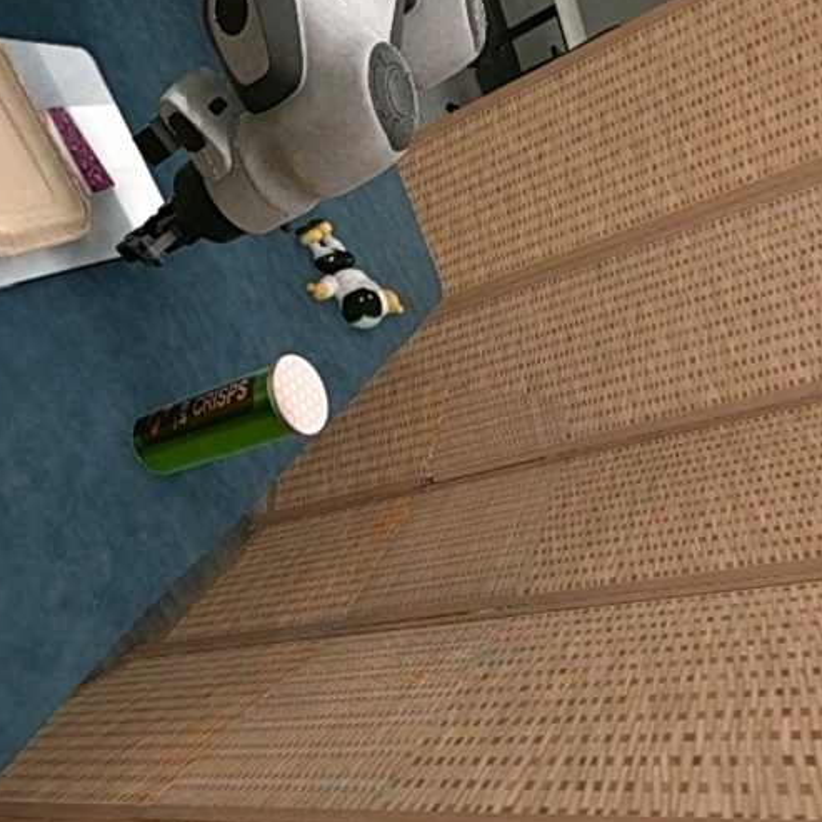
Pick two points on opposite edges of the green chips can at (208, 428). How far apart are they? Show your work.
Actual span: about 6.9 cm
Edge pixels: (195, 393), (219, 458)
Apparent span = sqrt((219 - 195)^2 + (458 - 393)^2) = 69 px
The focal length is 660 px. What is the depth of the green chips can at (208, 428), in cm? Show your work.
Depth = focal length * actual span / apparent span = 660 * 6.9 / 69 = 66.0 cm
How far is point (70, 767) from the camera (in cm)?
89.9
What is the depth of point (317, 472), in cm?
178.5
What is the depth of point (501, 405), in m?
1.554
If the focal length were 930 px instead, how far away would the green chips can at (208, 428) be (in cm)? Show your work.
Depth = focal length * actual span / apparent span = 930 * 6.9 / 69 = 93.0 cm
